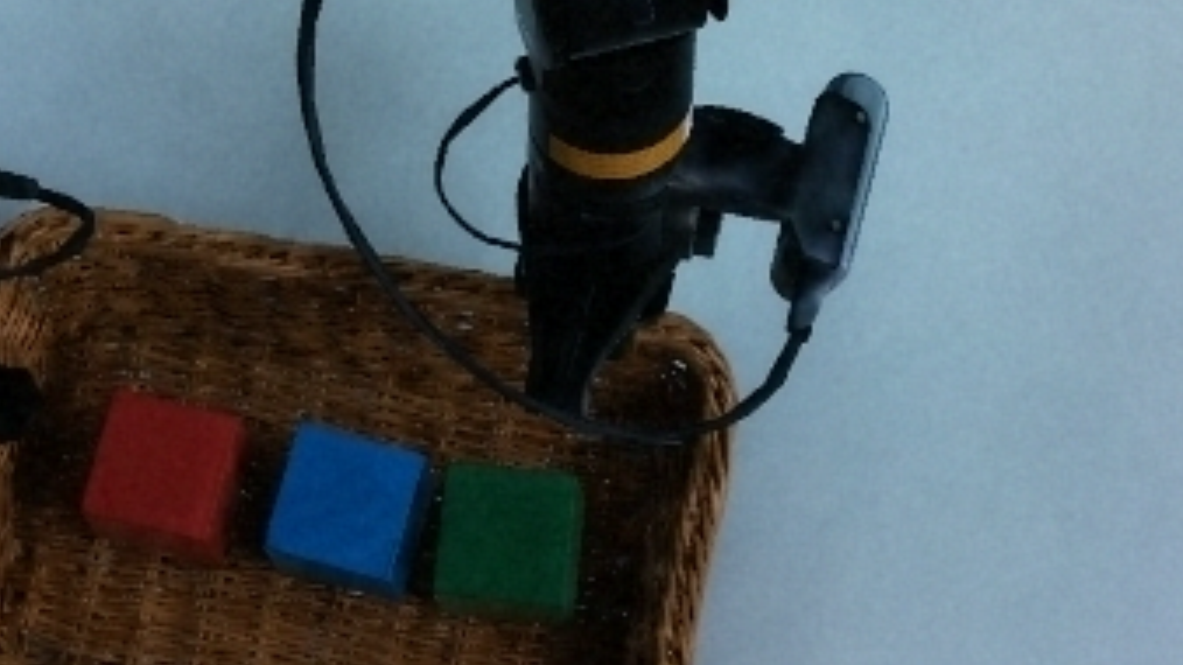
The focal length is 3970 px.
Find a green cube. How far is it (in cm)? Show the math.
Position in the image: (498, 516)
Edges: (501, 618), (516, 469)
Span in pixels = √((516 − 501)² + (618 − 469)²) = 150 px
True span ≈ 5.8 cm
Distance = focal length × true span / span in pixels = 3970 × 5.8 / 150 = 153.5 cm
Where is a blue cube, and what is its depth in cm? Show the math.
Position in the image: (365, 537)
Edges: (330, 583), (369, 441)
Span in pixels = √((369 − 330)² + (583 − 441)²) = 147 px
True span ≈ 5.8 cm
Distance = focal length × true span / span in pixels = 3970 × 5.8 / 147 = 156.6 cm
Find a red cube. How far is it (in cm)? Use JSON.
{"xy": [190, 453], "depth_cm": 148.0}
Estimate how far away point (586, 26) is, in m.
1.277
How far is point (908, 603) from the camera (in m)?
1.511
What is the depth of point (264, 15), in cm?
161.6
